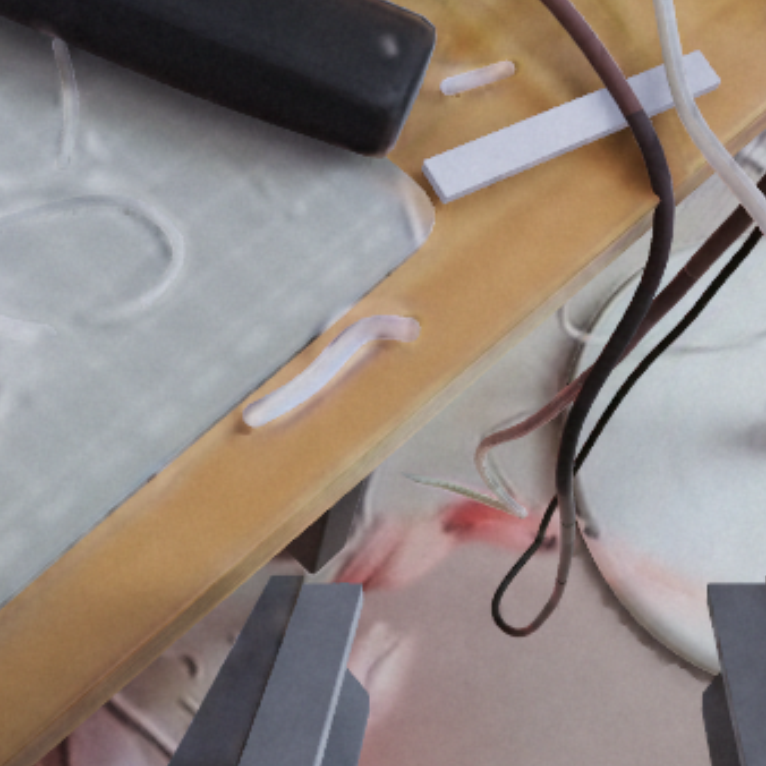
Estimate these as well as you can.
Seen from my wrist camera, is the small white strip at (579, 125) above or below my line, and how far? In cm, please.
4.8 cm up.
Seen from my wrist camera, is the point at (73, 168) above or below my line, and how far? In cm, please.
4.7 cm up.
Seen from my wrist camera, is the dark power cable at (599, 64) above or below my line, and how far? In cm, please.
5.9 cm up.
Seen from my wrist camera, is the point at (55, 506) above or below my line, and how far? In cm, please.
0.4 cm up.
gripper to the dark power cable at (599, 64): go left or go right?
Right.
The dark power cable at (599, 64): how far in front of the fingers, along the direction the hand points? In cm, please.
About 10.9 cm.
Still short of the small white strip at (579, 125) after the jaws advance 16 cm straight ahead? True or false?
False.
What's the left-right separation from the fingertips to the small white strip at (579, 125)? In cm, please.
0.7 cm to the right.
